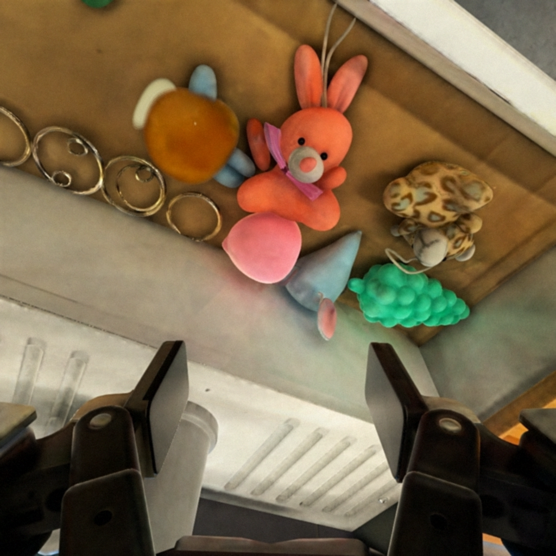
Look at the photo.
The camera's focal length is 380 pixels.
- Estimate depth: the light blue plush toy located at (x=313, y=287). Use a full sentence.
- Along the camera's viewing axis, the light blue plush toy located at (x=313, y=287) is 24.1 cm out.
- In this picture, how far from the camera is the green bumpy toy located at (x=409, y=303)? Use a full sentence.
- The z-distance from the camera to the green bumpy toy located at (x=409, y=303) is 24.1 cm.
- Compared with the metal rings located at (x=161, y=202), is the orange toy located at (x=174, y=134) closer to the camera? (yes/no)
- Yes.
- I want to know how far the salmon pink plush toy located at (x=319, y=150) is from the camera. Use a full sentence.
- Seen from the camera, the salmon pink plush toy located at (x=319, y=150) lies at a depth of 17.7 cm.
